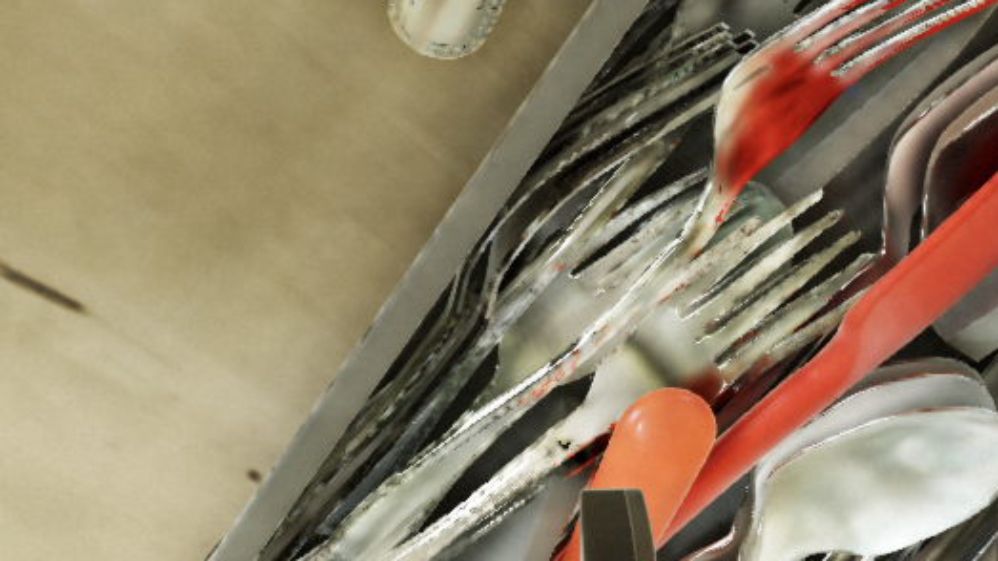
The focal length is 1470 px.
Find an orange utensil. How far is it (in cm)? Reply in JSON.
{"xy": [670, 439], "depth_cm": 32.0}
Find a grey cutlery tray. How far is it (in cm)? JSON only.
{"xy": [506, 157], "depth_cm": 28.3}
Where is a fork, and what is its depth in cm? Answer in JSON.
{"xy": [661, 355], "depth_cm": 33.6}
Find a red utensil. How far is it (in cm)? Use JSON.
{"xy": [894, 317], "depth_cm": 31.1}
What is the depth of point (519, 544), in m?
0.333
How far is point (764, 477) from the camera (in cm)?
35.6
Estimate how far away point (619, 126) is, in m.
0.287
